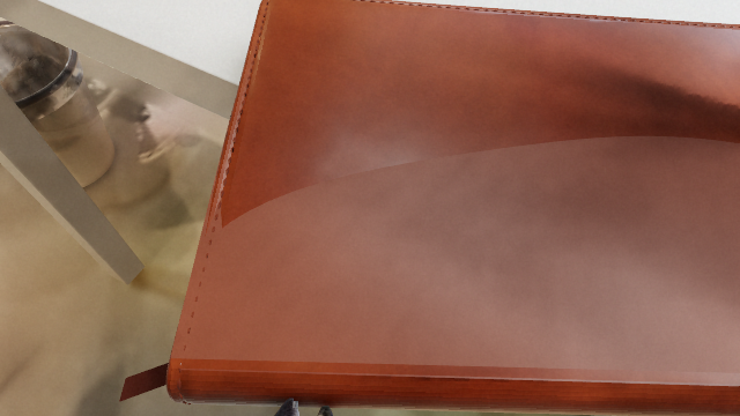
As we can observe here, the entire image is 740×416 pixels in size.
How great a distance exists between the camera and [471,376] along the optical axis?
98 mm

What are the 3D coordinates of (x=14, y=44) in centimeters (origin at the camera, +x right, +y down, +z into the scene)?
(-74.7, -34.4, 92.6)

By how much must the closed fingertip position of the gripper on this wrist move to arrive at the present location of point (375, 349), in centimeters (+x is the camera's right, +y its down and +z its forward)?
(1.6, -1.6, 0.1)

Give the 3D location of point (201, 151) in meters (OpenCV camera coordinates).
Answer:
(-0.425, -0.142, 1.115)

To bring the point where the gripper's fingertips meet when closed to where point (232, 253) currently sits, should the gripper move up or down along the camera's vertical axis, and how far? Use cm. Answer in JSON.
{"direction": "up", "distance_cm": 3.7}

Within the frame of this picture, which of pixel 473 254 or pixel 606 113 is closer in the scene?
pixel 473 254

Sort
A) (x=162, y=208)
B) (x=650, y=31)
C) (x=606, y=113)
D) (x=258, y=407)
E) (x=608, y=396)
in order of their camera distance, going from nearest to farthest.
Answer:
(x=608, y=396) → (x=606, y=113) → (x=650, y=31) → (x=258, y=407) → (x=162, y=208)

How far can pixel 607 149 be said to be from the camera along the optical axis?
5.48 inches

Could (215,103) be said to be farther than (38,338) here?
No

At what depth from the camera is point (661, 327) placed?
107mm

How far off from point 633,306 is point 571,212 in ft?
0.095

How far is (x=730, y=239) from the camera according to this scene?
12.3 centimetres

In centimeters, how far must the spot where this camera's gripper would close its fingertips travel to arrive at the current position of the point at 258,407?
78.5

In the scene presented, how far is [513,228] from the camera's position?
12.0 centimetres

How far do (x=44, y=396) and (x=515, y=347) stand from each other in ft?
3.157

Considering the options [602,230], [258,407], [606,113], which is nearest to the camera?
[602,230]

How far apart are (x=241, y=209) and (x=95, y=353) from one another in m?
0.900

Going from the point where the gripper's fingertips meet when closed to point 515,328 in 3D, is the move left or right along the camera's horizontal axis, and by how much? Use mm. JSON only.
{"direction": "right", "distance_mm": 49}

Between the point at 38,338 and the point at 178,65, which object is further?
the point at 38,338

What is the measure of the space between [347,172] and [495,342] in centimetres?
6.0

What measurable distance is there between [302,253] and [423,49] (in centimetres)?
9.2

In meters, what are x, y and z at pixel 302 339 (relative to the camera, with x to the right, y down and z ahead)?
(-0.015, 0.030, 0.100)

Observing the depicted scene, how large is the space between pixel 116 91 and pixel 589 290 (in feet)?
4.521

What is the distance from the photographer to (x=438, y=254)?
0.114 meters

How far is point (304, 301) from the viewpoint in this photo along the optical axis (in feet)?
0.344

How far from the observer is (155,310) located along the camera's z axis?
2.891ft

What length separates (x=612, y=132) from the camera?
0.144m
